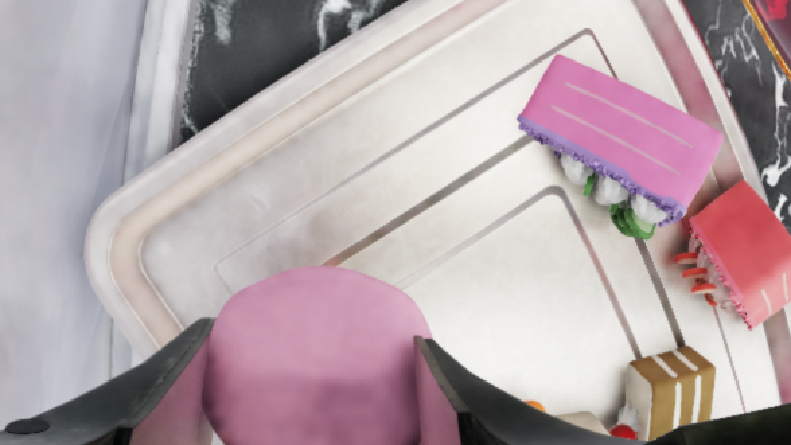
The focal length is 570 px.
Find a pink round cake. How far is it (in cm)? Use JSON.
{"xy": [334, 387], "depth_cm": 12.4}
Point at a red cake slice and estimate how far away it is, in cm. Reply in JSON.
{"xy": [728, 264], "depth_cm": 17.8}
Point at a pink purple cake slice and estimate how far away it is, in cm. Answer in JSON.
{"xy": [643, 133], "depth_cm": 17.3}
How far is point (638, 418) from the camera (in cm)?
20.5
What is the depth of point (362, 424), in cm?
11.9
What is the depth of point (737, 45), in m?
0.201
